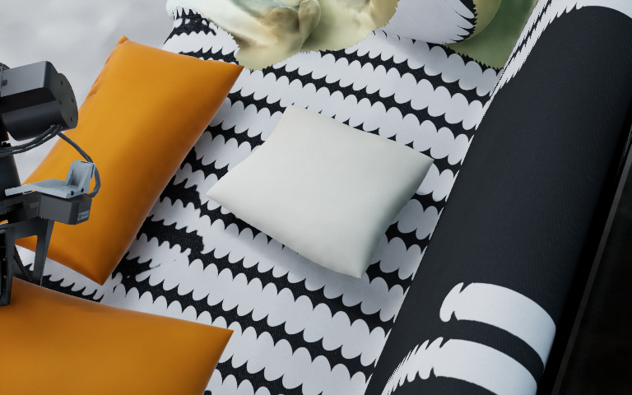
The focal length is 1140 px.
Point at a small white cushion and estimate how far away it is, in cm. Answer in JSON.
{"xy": [336, 167], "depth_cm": 146.1}
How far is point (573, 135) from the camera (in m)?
1.235
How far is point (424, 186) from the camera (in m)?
1.560
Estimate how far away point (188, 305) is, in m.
1.443
